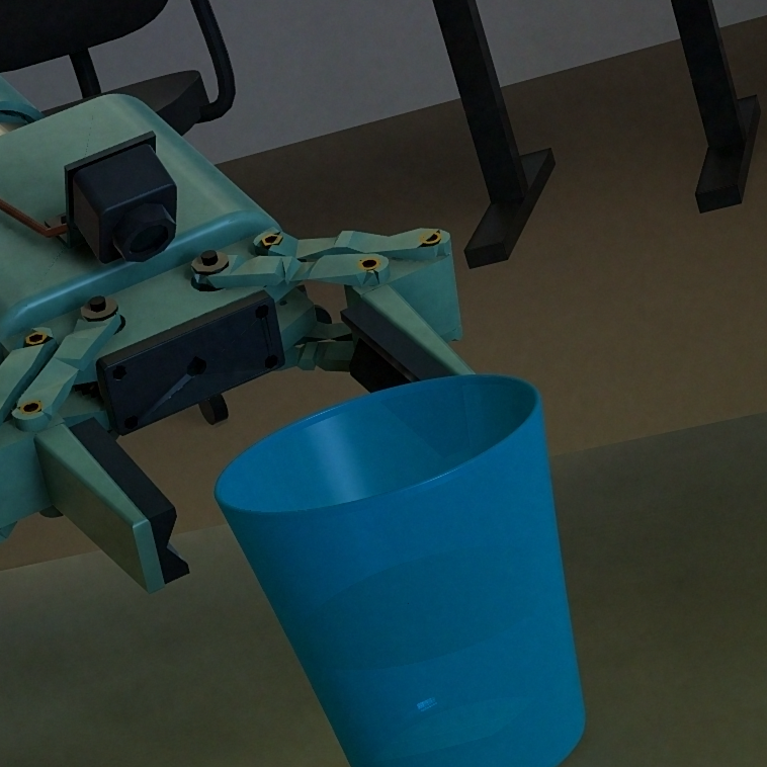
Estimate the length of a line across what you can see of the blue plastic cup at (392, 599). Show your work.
True span: about 6.6 cm
Edge pixels: (277, 616), (563, 576)
Apparent span = sqrt((563 - 277)^2 + (616 - 576)^2) = 289 px
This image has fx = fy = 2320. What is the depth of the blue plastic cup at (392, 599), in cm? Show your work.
Depth = focal length * true span / apparent span = 2320 * 6.6 / 289 = 53.0 cm
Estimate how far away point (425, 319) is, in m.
0.65
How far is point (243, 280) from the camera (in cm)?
64.3
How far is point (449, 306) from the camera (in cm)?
64.7
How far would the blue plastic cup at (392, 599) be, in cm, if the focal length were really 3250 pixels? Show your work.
Depth = focal length * true span / apparent span = 3250 * 6.6 / 289 = 74.2 cm
